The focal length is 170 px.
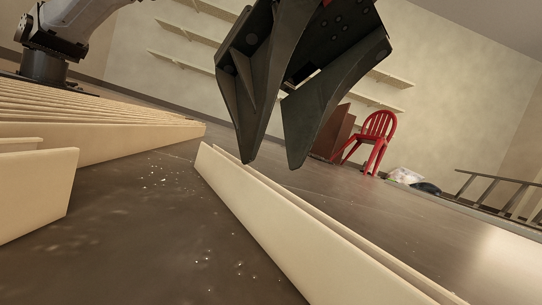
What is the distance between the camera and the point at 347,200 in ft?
1.12

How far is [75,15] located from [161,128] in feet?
0.97

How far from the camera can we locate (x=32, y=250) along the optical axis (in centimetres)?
6.8

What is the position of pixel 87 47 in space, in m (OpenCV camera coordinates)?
(-0.433, -0.248, 0.406)

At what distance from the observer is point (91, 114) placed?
18.7 centimetres

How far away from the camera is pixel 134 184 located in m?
0.14

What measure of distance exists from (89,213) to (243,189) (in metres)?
0.09

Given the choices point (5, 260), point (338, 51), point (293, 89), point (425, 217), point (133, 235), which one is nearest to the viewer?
point (5, 260)

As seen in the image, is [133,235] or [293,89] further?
[293,89]

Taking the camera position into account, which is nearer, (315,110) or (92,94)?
(315,110)

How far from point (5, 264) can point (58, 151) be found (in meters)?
0.04

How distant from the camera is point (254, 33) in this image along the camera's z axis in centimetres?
11.1

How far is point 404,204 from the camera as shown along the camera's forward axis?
54.3 centimetres

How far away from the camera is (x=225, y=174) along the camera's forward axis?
16.7 cm

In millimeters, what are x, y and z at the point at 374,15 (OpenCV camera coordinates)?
(69, -91, 113)

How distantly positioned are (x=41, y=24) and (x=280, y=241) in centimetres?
57.8

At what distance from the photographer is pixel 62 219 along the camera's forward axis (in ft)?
0.28

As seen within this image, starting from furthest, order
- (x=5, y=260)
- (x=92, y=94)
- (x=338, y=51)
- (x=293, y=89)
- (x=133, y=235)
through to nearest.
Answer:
1. (x=92, y=94)
2. (x=293, y=89)
3. (x=338, y=51)
4. (x=133, y=235)
5. (x=5, y=260)

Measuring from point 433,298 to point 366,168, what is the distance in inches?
69.09

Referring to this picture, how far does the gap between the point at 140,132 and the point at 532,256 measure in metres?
0.79

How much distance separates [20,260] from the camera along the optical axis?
63 mm

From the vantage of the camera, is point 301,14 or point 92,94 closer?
point 301,14

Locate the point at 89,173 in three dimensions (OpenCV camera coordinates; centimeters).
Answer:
(-14.3, 1.7, 13.6)
